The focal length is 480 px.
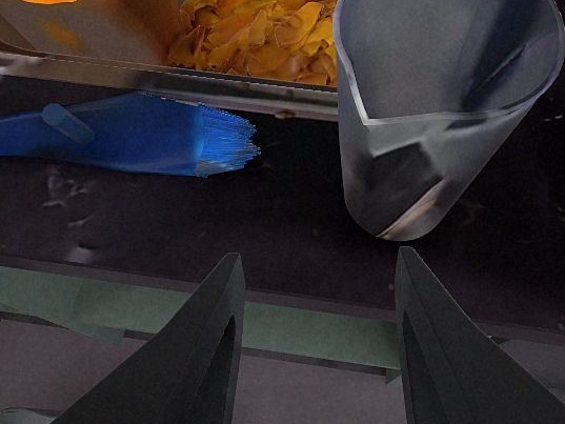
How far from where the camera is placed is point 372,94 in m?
0.28

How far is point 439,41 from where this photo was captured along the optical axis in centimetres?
24.7

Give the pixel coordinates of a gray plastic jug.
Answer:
(423,64)

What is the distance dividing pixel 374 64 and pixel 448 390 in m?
0.22

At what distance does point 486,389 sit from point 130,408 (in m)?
0.05

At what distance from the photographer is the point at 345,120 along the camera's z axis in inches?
8.64

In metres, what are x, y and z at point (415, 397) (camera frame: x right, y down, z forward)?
(0.028, 0.039, 0.099)

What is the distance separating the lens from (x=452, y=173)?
0.696 feet

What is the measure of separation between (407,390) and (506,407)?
44 mm

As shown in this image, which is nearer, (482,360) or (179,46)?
(482,360)

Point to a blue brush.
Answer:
(138, 148)

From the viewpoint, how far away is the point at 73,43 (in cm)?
47.7

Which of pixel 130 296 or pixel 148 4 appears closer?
pixel 148 4

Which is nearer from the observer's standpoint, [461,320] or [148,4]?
[461,320]

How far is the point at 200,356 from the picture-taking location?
8.7 centimetres

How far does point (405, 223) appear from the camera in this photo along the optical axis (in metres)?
0.28

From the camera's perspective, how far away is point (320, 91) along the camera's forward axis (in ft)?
1.21

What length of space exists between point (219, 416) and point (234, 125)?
0.26 meters

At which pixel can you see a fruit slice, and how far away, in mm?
[290, 35], 455 mm

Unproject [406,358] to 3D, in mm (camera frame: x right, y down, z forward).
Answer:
(28, 32, 104)
